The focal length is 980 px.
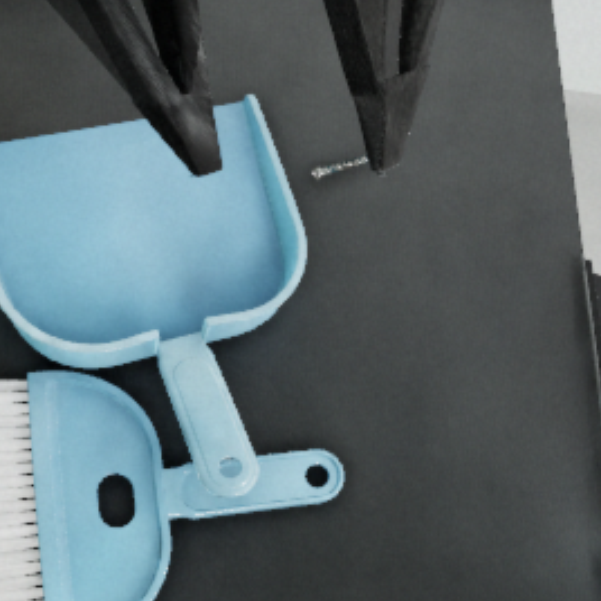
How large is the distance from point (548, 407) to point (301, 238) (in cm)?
15.7

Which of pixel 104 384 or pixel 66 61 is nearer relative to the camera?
pixel 104 384

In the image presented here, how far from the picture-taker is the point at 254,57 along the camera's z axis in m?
0.538

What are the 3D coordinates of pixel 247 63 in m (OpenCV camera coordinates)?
(-0.027, -0.126, 0.535)

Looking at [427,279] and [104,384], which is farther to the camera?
[427,279]

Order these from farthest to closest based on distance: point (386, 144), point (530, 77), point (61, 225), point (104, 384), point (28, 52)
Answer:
point (530, 77)
point (28, 52)
point (61, 225)
point (104, 384)
point (386, 144)

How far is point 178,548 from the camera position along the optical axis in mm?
437

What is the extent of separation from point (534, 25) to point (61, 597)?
0.417 metres

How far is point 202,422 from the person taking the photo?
1.399 ft

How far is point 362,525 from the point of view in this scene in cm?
45.7

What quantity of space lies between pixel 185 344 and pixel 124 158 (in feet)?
0.351

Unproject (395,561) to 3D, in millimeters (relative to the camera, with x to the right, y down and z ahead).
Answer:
(45, 124, 454)

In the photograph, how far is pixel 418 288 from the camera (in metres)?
0.509

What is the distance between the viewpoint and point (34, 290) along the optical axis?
46.4cm

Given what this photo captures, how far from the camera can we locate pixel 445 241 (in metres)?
0.523

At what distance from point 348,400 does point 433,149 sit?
155 millimetres

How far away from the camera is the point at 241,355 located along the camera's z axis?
0.476 meters
